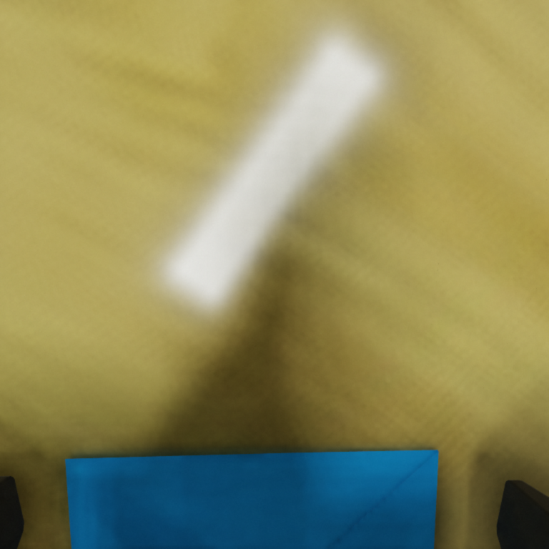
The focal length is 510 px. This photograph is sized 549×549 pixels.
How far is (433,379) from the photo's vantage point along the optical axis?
0.381ft

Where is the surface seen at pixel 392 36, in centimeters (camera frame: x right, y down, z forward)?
(2.4, -4.9, 10.5)

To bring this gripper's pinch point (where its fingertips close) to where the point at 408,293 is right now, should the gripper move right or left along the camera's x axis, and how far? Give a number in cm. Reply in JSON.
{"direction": "right", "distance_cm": 3.3}

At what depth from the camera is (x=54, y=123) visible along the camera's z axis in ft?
0.353

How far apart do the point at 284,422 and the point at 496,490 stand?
0.052 metres

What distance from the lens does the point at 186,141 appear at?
0.355 ft

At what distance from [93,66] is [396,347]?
0.088 meters

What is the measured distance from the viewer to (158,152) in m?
0.108

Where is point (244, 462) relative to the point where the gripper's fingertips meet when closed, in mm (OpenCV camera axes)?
(-4, -4, 12)

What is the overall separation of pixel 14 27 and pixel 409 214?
0.090m

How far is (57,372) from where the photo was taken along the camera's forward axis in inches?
4.57

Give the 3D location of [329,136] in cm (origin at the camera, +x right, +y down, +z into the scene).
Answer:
(1.1, -2.9, 10.8)

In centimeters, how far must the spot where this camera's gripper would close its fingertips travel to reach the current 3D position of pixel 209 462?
1.7

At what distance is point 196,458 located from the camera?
0.385ft

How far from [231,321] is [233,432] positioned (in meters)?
0.026

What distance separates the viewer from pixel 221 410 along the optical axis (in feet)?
0.385

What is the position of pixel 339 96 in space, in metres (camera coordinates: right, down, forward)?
(0.013, -0.037, 0.107)

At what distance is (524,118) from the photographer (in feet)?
0.352

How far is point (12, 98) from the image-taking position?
107 mm

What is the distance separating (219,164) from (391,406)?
0.217 ft

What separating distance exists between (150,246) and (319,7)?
60mm
